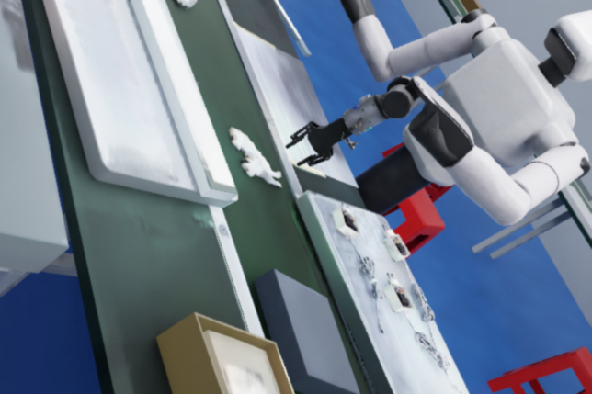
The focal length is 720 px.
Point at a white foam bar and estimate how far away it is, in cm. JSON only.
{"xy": [192, 138], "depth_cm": 132.8}
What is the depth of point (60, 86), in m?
1.23
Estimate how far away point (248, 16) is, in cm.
208.6
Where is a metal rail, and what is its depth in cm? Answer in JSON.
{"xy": [290, 178], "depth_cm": 167.9}
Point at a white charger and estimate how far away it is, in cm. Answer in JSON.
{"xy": [397, 295], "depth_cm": 160.8}
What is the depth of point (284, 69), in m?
2.05
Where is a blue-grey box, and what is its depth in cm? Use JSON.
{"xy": [313, 361], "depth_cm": 123.4}
